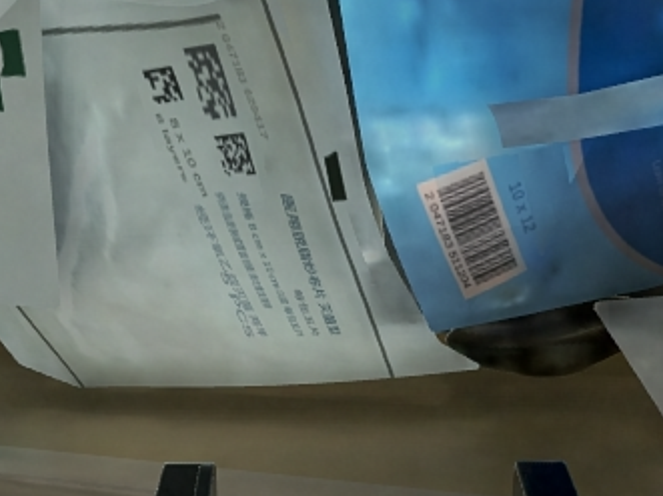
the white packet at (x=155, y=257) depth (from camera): 10.0 inches.
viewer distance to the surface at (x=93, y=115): 9.6 inches.
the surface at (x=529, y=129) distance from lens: 8.2 inches.
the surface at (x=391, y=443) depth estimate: 9.9 inches.
